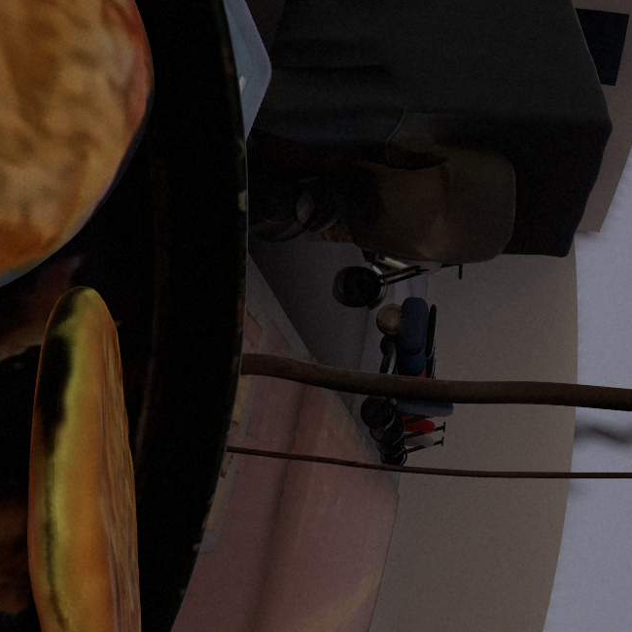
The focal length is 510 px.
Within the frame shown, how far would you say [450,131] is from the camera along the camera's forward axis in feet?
5.872

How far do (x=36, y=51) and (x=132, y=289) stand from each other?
0.138m

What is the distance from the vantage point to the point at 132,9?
198mm

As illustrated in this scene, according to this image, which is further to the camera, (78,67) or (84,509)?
(78,67)

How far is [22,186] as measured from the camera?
6.34 inches

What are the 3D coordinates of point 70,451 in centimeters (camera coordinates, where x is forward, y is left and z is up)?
(9.8, 5.2, -2.9)

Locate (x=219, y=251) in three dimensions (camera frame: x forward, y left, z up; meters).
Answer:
(0.268, 0.052, 0.035)

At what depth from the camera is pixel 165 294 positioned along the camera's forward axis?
0.904ft

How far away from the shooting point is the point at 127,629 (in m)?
0.143

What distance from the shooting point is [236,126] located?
242 mm

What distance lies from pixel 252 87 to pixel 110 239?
27.0 centimetres

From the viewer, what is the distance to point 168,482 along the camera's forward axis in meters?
0.271

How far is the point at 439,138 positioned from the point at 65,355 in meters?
1.936

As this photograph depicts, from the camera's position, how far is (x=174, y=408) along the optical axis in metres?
0.281

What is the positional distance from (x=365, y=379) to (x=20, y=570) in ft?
5.084

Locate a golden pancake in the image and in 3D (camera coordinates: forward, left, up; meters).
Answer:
(73,507), at (0.092, 0.049, -0.040)

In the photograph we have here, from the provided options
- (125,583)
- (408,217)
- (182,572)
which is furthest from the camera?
(408,217)

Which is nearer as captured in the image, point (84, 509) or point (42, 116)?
point (84, 509)
